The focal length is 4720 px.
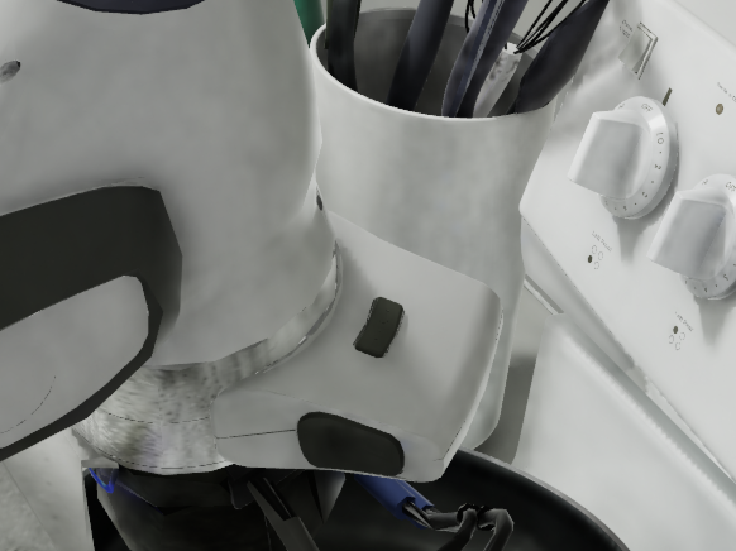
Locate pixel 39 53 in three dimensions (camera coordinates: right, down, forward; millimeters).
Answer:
(-87, -59, 1247)

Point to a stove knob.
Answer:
[645, 139]

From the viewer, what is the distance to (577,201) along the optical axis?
2.117 m

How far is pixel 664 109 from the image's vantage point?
206.9 centimetres

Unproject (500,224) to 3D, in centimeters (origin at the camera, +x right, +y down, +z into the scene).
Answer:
(6.1, -2.4, 217.9)

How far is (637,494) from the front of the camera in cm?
213.1

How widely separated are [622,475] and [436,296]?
786 millimetres

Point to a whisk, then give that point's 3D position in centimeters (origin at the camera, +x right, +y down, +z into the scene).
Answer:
(506, 65), at (6.5, -9.8, 220.1)

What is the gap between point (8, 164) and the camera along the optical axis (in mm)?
1247

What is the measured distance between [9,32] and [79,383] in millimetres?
99

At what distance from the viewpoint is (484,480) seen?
213.6 cm

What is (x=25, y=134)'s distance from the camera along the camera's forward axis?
1.248 meters

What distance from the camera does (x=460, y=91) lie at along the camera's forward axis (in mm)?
2147

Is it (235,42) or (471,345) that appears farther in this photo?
(471,345)

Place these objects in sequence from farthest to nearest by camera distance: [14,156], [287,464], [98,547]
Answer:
[98,547] > [287,464] > [14,156]

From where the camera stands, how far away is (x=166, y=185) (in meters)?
1.274

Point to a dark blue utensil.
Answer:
(497, 6)

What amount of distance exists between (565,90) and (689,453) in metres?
0.312

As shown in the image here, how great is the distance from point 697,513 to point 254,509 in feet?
2.370

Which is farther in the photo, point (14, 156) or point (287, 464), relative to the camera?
point (287, 464)
